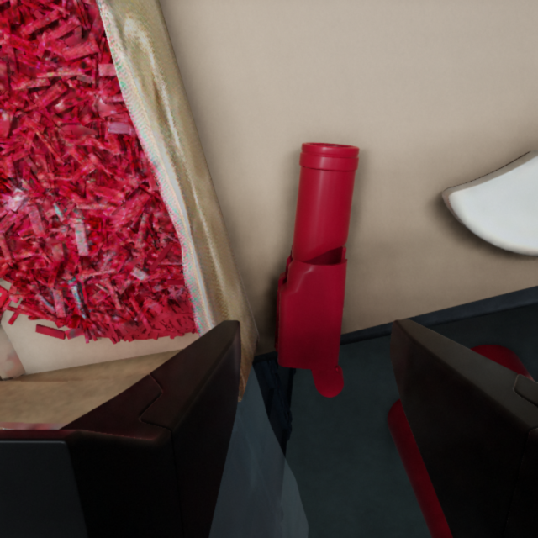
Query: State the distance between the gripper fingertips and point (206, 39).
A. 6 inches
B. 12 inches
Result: A
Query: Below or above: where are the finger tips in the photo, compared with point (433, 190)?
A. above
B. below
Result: B
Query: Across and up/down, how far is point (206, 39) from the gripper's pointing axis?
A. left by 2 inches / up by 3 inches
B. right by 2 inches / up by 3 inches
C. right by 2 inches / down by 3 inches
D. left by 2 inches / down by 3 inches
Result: A
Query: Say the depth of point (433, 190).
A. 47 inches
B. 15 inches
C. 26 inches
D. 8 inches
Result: D
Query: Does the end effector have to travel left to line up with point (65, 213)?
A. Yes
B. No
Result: A
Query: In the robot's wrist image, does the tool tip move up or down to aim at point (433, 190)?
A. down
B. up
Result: B
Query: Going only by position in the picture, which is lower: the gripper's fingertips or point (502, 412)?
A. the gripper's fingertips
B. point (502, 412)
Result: B
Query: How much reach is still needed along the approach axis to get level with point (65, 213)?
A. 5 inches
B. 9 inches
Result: A
